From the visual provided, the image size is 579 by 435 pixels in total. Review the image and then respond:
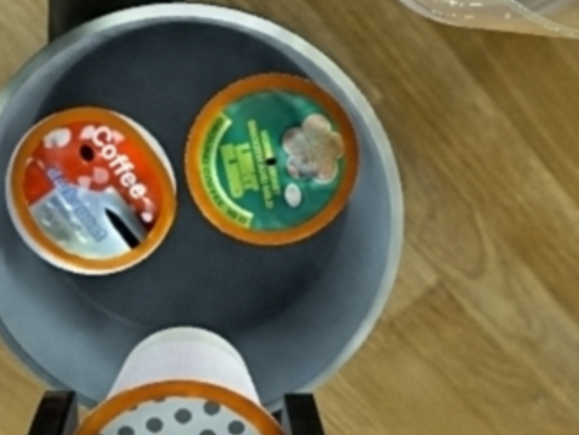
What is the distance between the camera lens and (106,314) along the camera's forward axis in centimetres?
26.2

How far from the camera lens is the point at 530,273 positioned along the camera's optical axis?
11.12 inches

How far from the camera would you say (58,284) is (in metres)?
0.253

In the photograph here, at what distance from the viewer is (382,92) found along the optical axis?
257 mm

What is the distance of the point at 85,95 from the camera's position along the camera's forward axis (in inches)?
9.54

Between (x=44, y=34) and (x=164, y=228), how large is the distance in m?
0.084

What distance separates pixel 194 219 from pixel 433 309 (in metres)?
0.098

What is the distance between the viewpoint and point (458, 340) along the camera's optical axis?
287 mm

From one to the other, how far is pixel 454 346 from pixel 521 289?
0.033 m

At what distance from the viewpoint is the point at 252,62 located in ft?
0.807

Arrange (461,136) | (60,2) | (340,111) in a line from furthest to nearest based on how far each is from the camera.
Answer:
(461,136)
(340,111)
(60,2)

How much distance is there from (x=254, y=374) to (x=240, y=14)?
11.6cm

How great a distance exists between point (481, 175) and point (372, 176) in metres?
0.064

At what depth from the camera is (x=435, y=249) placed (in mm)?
275

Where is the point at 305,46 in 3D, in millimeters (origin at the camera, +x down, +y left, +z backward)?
(-44, -4, -190)

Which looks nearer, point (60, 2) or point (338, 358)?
point (60, 2)

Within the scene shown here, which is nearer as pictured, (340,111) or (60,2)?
(60,2)

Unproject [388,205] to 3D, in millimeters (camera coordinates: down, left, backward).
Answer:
(-3, -28, -209)

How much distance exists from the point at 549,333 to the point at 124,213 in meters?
0.175

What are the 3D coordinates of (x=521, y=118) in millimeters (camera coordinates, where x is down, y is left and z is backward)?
(-35, -81, -266)

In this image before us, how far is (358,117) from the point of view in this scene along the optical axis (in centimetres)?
20.5

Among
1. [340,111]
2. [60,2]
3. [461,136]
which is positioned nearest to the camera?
[60,2]
